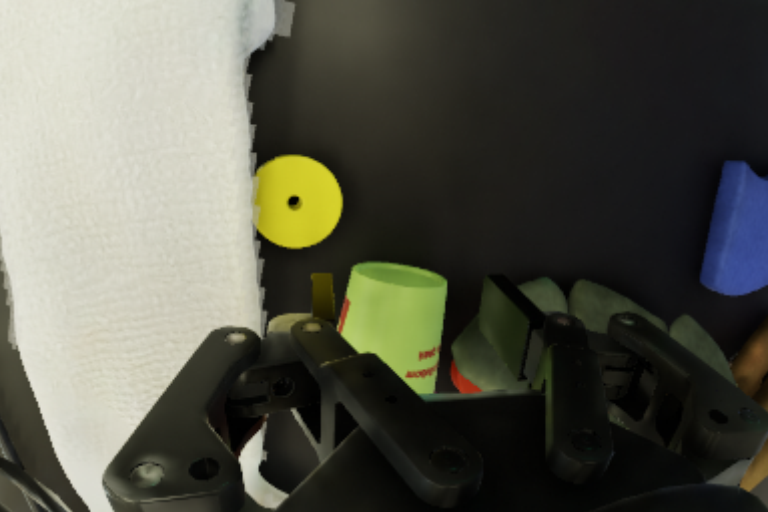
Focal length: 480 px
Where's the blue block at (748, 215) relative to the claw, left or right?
Right for the blue block at (748, 215).
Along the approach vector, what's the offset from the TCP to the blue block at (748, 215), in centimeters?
Roughly 1.7 cm ahead of the tips.
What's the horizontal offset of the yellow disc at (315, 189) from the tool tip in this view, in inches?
Should be 1.3 in to the left.
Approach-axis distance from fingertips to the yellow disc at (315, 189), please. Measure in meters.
Looks like 0.021 m.
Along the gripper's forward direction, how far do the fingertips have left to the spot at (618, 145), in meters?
0.035 m ahead.
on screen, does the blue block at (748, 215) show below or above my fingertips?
The blue block at (748, 215) appears above the fingertips in the 2D image.
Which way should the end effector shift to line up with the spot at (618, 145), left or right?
Right for the spot at (618, 145).
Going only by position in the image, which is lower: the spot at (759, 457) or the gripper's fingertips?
The spot at (759, 457) is lower in the image.
